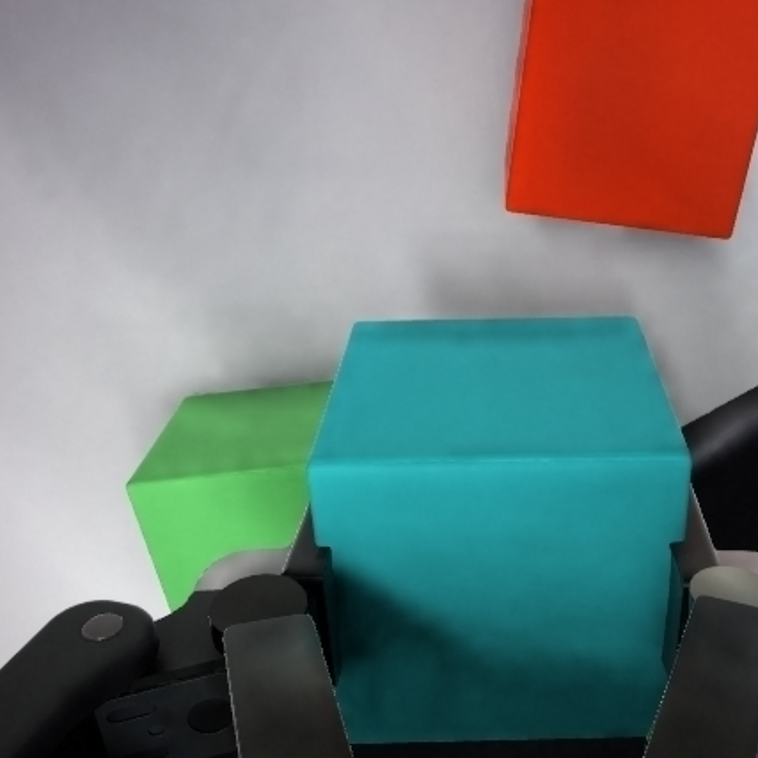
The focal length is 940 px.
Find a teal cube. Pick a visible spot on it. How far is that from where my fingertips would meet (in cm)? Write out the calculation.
Where the fingertips would meet: at (501, 489), depth ≈ 17.0 cm
Teal cube: at (462, 457), depth ≈ 13.1 cm
Ahead = object depth - fingertip depth = 13.1 - 17.0 = -3.9 cm
Right of the fingertips ≈ -0.5 cm
Down from the fingertips ≈ -0.8 cm
Straight-line distance = sqrt(ahead^2 + right^2 + down^2) = sqrt((-3.9)^2 + (-0.5)^2 + (-0.8)^2) = 4.0 cm
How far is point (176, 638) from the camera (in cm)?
12.3
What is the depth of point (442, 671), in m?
0.147
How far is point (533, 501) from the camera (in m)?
0.133
